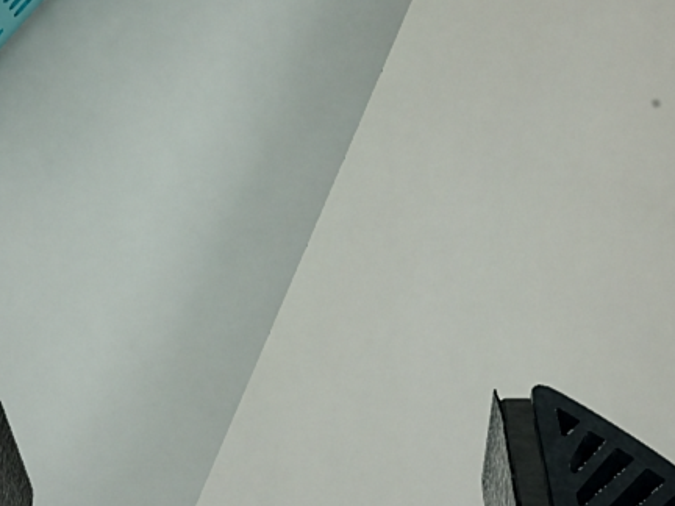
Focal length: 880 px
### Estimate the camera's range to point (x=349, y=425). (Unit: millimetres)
385

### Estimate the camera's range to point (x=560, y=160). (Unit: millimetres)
401

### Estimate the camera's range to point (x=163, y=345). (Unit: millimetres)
489

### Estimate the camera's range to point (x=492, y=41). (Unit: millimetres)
401

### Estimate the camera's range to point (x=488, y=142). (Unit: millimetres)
398

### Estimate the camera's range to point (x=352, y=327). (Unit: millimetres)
387

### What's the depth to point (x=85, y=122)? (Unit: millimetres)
492

